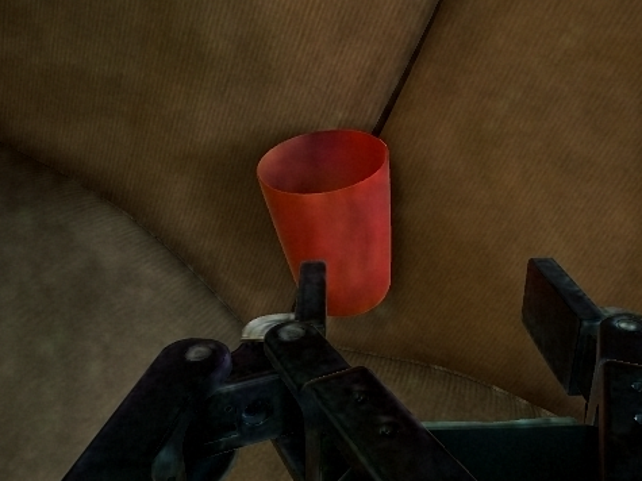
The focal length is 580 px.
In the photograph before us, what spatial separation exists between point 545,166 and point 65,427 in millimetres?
273

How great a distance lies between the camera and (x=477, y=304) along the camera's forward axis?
362 millimetres

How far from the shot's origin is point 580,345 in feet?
0.432

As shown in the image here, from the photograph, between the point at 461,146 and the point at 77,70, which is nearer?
the point at 461,146

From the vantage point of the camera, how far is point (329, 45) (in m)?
0.325

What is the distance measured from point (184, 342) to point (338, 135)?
9.63 inches

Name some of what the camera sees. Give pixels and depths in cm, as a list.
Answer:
- red cup [315,201]: 29.3 cm

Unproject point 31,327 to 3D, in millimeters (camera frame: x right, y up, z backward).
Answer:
(-136, -41, -285)

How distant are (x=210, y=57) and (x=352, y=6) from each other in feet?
0.291

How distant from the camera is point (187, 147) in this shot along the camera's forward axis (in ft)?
1.227

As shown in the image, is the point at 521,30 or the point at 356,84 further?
the point at 356,84

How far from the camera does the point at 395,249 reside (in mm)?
377

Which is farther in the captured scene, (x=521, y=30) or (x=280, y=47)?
(x=280, y=47)

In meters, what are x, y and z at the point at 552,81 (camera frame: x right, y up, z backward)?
(0.119, 0.082, -0.292)

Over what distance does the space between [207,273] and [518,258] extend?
0.211 m

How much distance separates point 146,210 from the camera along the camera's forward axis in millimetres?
403

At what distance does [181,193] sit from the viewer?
1.283 ft

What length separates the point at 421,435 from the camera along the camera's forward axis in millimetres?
86
